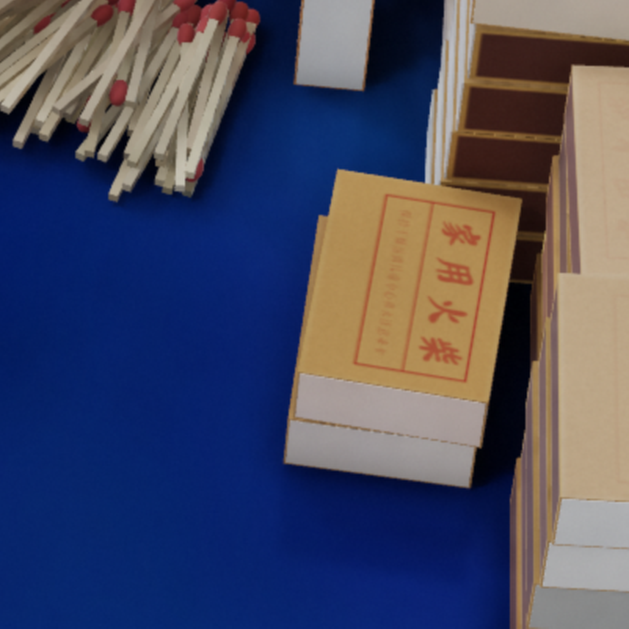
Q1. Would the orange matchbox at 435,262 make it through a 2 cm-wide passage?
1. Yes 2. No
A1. 2.

